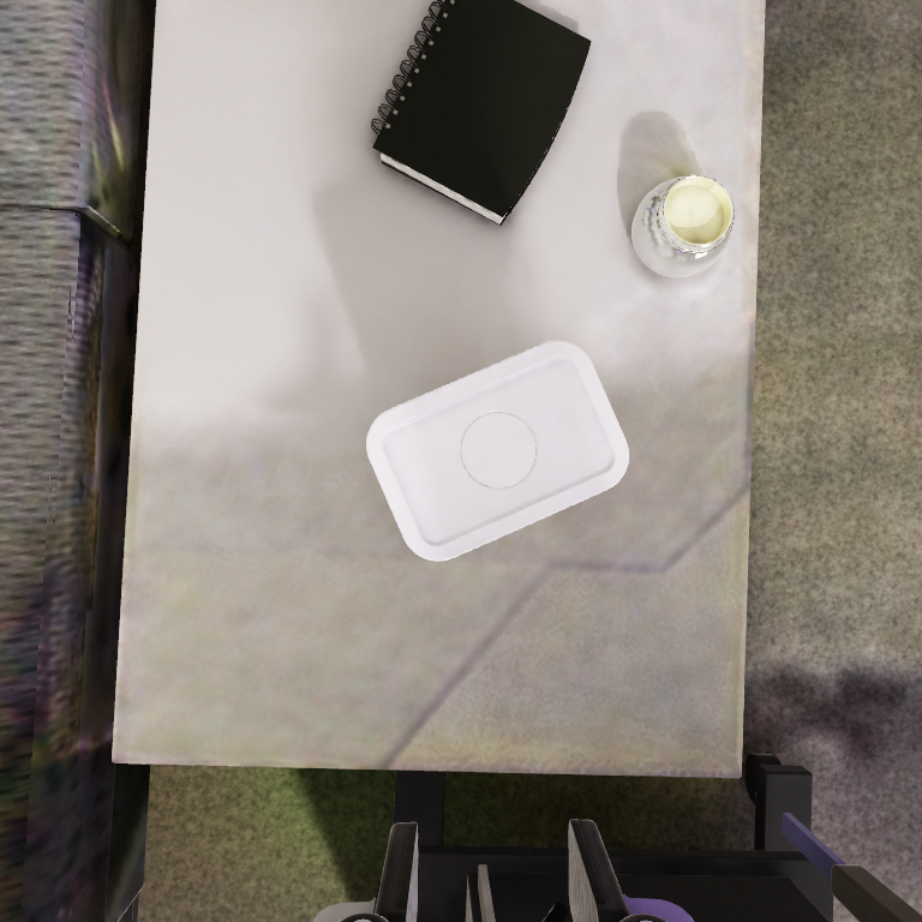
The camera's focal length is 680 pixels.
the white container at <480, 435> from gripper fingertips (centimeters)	29.8
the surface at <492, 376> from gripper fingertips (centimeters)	31.4
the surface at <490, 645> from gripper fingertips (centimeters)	43.8
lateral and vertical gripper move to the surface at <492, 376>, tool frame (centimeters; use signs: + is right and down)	[1.3, -15.6]
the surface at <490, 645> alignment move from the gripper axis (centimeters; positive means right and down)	[1.8, 6.0]
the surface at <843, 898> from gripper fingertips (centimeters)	41.3
